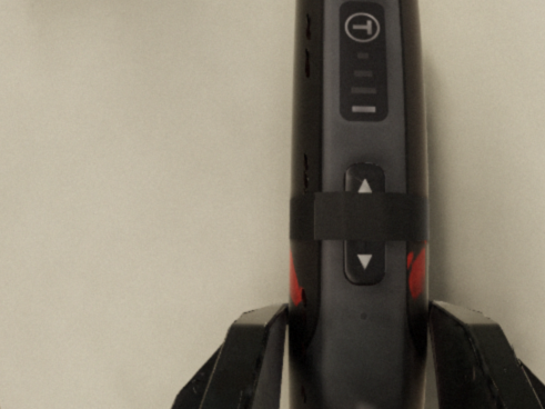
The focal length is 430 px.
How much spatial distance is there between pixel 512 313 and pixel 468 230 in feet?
0.106

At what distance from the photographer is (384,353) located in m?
0.082

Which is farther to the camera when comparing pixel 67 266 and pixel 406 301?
pixel 67 266

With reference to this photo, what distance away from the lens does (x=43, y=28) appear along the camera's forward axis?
15.7 centimetres

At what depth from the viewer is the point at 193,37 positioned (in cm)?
14.5

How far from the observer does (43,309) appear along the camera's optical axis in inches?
5.77

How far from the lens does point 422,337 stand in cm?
8.6

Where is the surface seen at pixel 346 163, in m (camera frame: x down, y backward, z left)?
(-0.009, -0.088, -0.015)

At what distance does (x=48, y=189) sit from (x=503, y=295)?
0.549 ft

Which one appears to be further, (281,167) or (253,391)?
(281,167)

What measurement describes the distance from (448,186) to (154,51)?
11.3cm

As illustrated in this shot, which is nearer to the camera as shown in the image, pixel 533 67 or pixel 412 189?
pixel 412 189

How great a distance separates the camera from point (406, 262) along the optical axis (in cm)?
8.4

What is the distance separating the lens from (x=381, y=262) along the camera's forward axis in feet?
0.272

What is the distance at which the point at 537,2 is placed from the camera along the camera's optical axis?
128mm

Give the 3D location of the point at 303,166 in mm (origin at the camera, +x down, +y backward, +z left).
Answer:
(-8, -93, -7)

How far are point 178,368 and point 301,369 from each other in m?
0.065
